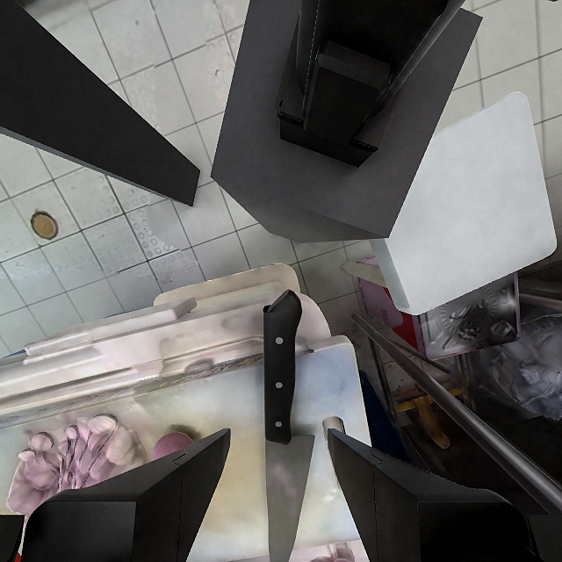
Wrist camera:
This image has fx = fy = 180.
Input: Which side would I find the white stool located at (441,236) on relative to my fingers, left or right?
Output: It's right for the white stool located at (441,236).
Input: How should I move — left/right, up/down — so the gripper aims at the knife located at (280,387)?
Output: Shift 0.1 cm to the right and 2.4 cm up.
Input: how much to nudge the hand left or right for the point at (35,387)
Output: About 21.9 cm to the left, I think.
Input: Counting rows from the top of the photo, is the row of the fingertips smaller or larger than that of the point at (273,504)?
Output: The row number is smaller for the fingertips.
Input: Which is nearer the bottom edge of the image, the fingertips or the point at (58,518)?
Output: The point at (58,518) is closer to the bottom edge than the fingertips.
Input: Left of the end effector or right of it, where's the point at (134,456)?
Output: Looks like left.
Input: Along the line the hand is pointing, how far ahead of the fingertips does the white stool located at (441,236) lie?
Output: It's 19.2 cm.
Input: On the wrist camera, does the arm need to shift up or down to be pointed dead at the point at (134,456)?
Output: Head down to aim at the point at (134,456).
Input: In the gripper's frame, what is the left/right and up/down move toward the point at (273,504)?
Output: Slide 0.6 cm to the left and 9.8 cm down.
